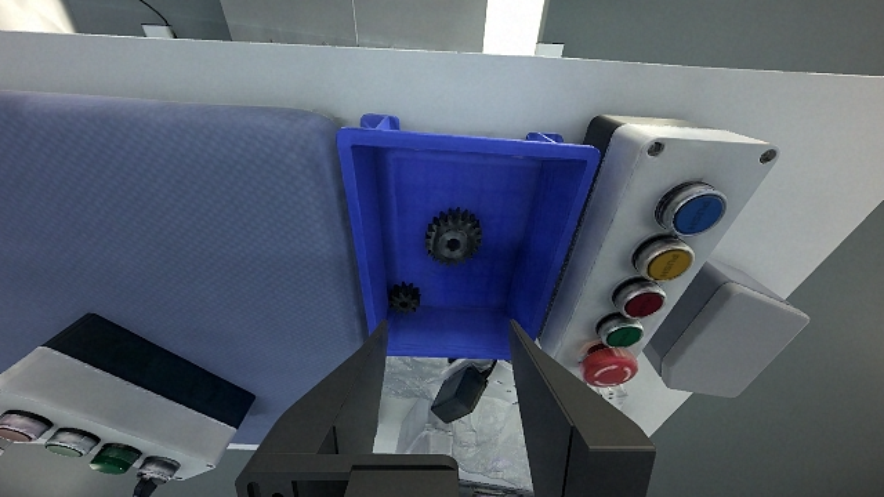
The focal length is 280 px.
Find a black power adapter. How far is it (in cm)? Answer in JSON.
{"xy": [457, 401], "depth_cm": 28.2}
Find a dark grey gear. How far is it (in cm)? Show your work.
Location: (441, 247)
Opposite edges: (425, 237), (480, 237)
Size in the image = 480 - 425 = 55 px
Real size ≈ 4.6 cm
Distance = focal length × real size / size in the image = 280 × 4.6 / 55 = 23.4 cm
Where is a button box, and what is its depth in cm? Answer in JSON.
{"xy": [66, 387], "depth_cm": 21.6}
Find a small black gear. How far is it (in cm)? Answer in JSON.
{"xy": [408, 303], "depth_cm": 26.7}
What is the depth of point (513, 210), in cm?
23.1
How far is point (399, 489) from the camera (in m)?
0.071
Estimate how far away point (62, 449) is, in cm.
22.1
